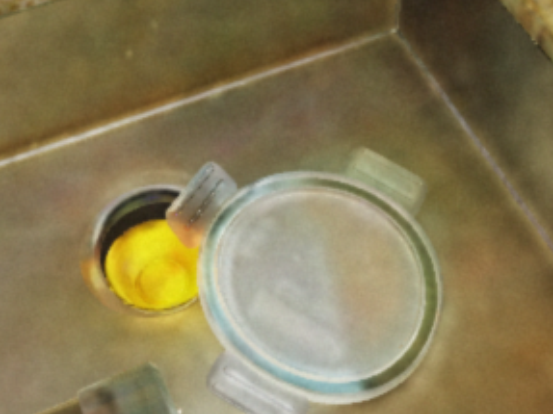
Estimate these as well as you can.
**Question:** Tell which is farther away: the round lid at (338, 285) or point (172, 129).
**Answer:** Point (172, 129), it's more distant.

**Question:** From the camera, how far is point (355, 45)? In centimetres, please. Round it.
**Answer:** I'd estimate 73 centimetres.

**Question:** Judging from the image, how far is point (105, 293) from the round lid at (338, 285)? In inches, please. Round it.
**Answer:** It's about 6 inches.

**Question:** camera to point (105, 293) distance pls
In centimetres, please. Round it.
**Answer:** That's 61 centimetres.

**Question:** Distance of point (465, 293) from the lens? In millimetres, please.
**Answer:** I'd say 594 millimetres.

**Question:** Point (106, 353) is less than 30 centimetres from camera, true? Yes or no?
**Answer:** No

